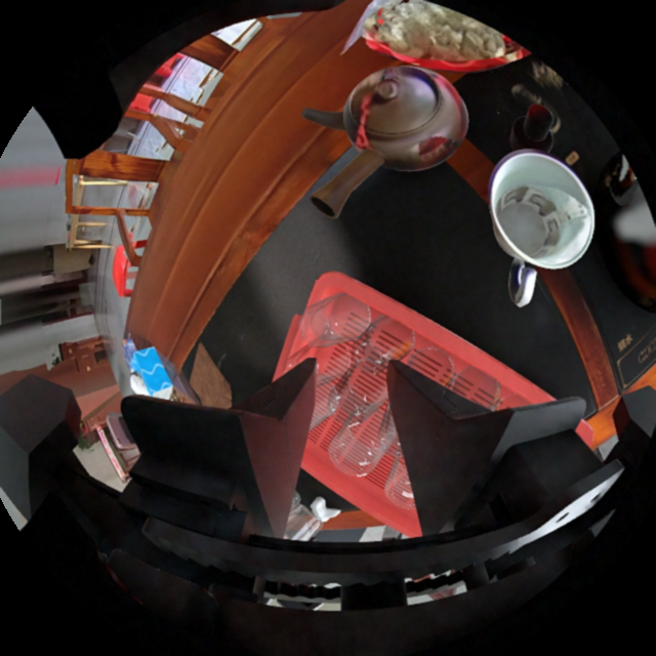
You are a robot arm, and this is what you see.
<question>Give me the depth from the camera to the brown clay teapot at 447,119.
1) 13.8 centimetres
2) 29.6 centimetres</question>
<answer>1) 13.8 centimetres</answer>
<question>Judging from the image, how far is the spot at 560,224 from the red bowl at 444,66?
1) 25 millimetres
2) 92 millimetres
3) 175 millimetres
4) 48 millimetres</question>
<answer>3) 175 millimetres</answer>
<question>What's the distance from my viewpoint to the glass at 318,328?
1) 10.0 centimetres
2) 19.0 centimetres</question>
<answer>2) 19.0 centimetres</answer>
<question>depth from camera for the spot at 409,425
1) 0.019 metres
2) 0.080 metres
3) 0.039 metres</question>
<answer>2) 0.080 metres</answer>
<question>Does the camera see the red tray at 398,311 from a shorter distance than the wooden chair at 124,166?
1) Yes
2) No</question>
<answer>1) Yes</answer>
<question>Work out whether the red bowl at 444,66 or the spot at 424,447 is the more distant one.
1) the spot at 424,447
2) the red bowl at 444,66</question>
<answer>2) the red bowl at 444,66</answer>
